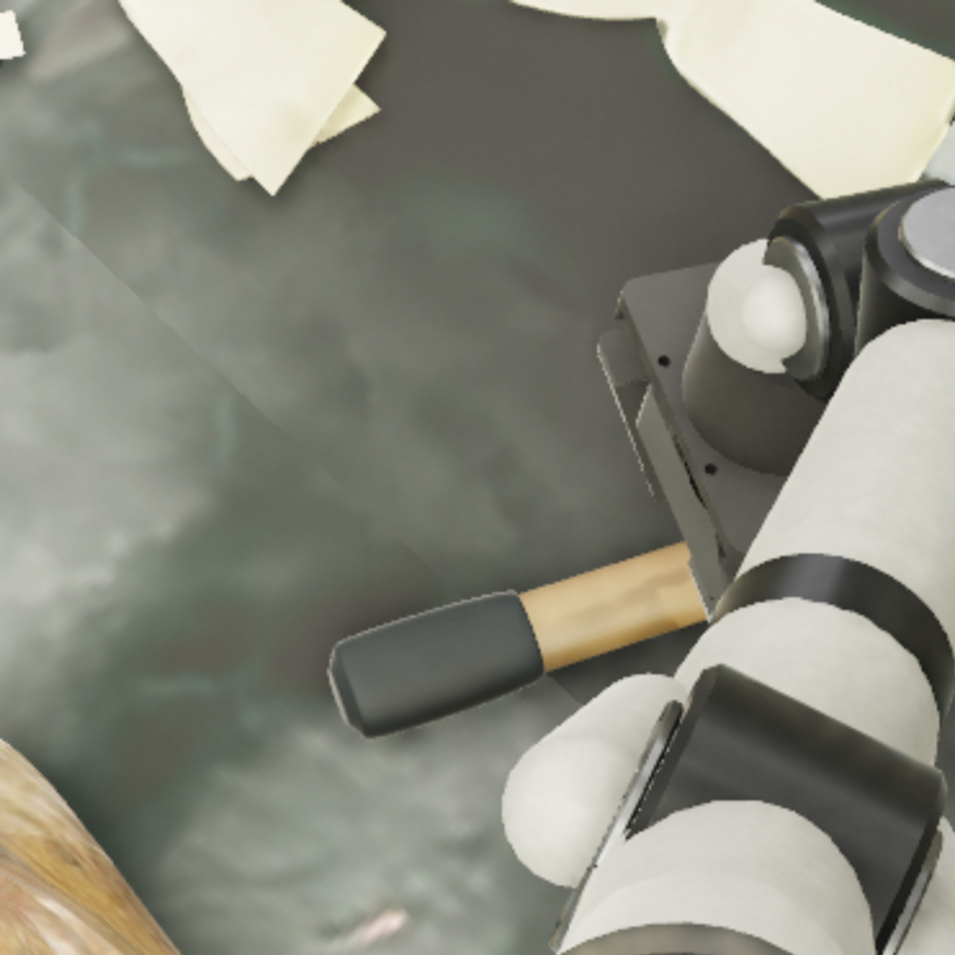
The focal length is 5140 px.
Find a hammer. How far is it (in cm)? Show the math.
Position in the image: (518, 631)
Edge pixels: (501, 592), (532, 684)
Size in pixels = √((532 − 501)² + (684 − 592)²) = 97 px
Physical size ≈ 3.1 cm
Depth = focal length × physical size ÷ size in pixels = 5140 × 3.1 ÷ 97 = 164.3 cm
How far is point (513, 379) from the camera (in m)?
1.69
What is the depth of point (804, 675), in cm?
123.7
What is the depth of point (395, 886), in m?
1.60
